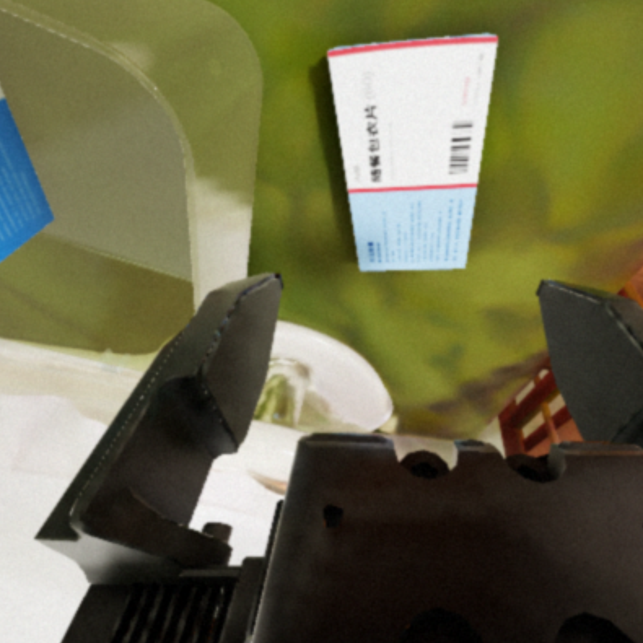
the spot at x=596, y=381 or the spot at x=39, y=183 nearer to camera
the spot at x=596, y=381
Given the spot at x=287, y=145 and the spot at x=274, y=20, return the one closer to the camera.
the spot at x=274, y=20
From the viewpoint of this shot, is the spot at x=371, y=321 under 7 inches away? Return a boolean.
false
Distance between the spot at x=274, y=20 and the spot at x=39, y=183 please
No need to be exact.
7 inches
Could you work out the distance between the spot at x=596, y=381 and the spot at x=371, y=321? No need to be exact.
9 inches
